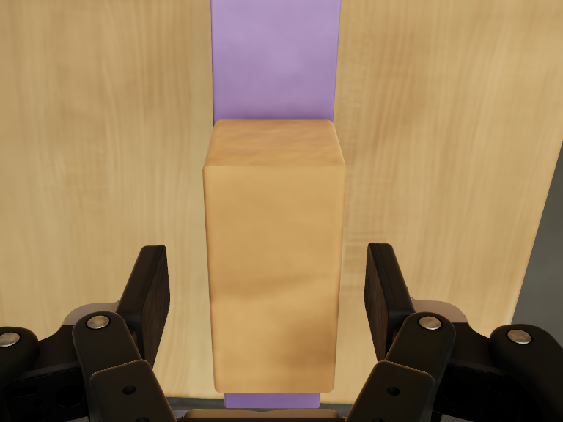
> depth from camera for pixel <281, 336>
Roughly 7.0 inches
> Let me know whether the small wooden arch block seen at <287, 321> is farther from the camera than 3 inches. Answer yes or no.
Yes
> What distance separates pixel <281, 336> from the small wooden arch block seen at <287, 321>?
Roughly 0.2 inches
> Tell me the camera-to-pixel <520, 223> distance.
Roughly 16.4 inches
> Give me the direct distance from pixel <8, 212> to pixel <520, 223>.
Roughly 13.4 inches
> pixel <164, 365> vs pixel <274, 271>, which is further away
Pixel <164, 365>
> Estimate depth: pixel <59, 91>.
Roughly 14.6 inches
